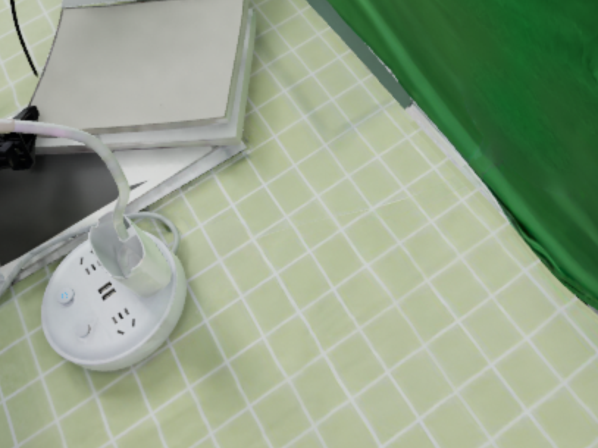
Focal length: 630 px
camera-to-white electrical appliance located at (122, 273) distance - 63.8 cm
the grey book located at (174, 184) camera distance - 70.8 cm
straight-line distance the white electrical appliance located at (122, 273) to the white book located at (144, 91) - 21.5 cm
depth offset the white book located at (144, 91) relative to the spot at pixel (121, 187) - 21.5 cm
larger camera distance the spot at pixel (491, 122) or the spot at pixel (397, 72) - the spot at pixel (397, 72)
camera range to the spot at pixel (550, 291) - 55.6 cm
